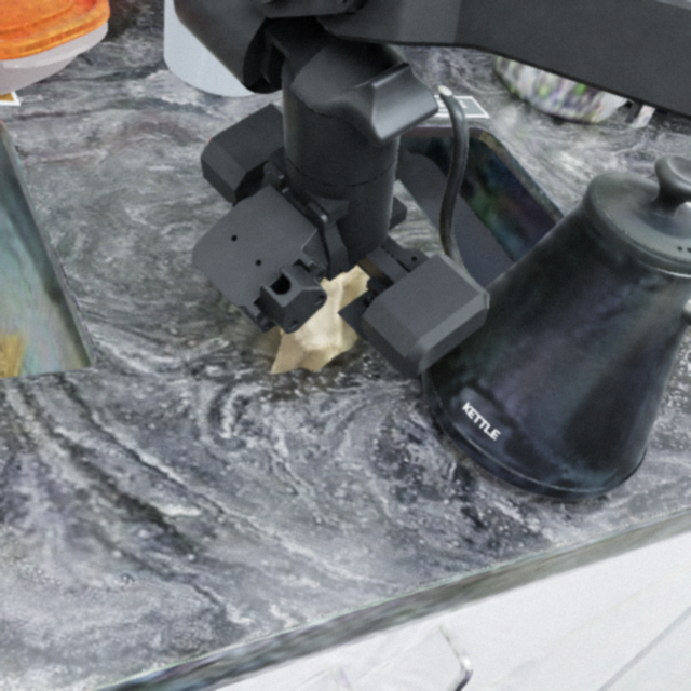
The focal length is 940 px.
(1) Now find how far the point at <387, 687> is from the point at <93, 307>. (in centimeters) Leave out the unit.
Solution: 32.4
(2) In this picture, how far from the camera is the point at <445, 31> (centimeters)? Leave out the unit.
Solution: 36.6
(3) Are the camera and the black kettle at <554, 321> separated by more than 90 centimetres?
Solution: No.
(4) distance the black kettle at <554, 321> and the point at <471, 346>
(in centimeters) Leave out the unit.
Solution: 5.9
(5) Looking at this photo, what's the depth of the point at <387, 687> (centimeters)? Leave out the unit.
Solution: 64.5
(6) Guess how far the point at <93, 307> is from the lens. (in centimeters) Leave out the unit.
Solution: 55.4
